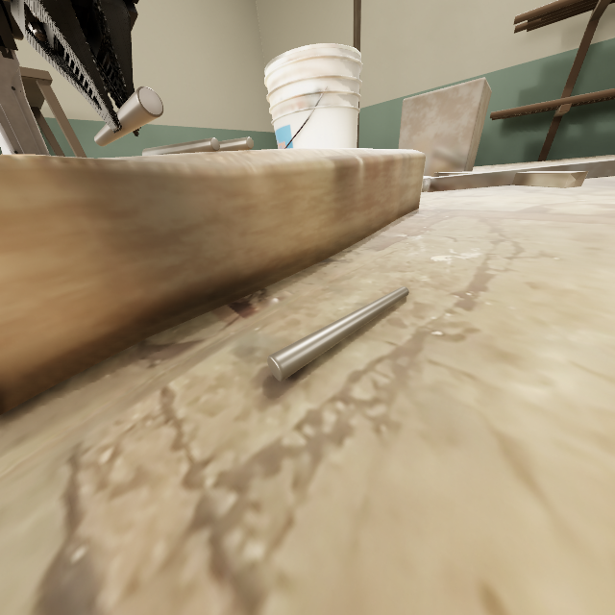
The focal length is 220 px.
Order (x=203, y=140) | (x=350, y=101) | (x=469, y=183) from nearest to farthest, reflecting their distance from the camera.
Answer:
(x=203, y=140)
(x=350, y=101)
(x=469, y=183)

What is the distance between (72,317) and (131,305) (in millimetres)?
36

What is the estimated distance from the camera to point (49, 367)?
0.522ft

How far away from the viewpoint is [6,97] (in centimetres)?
32.2

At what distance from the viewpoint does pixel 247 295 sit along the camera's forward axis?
0.850 ft

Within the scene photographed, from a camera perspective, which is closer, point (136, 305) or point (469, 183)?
point (136, 305)

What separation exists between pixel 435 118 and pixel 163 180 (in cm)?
168.2

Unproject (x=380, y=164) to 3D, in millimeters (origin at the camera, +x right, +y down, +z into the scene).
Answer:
(128, -251, 390)

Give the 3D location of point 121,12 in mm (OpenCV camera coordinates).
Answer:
(-147, -234, 176)

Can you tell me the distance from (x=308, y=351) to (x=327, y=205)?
0.235m

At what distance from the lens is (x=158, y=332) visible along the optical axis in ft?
0.687

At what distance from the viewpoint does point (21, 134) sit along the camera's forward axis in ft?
1.163

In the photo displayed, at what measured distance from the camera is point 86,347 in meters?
0.173

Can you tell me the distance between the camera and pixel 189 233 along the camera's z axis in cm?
19.9

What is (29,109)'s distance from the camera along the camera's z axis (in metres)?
0.345

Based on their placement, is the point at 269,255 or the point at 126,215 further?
the point at 269,255

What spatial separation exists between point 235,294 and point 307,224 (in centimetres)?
13.1

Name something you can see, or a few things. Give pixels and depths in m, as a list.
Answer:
- white bucket (319, 81): 0.618 m
- brown wooden plank (124, 271): 0.178 m
- silver metal pin (295, 361): 0.142 m
